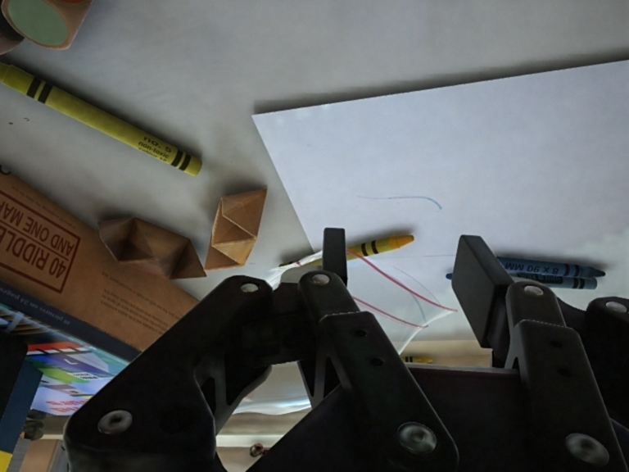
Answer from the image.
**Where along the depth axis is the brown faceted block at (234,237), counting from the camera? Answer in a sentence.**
Seen from the camera, the brown faceted block at (234,237) lies at a depth of 24.0cm.

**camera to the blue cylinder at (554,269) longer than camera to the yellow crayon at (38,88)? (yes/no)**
Yes

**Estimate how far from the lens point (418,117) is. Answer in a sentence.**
Along the camera's viewing axis, point (418,117) is 18.7cm out.

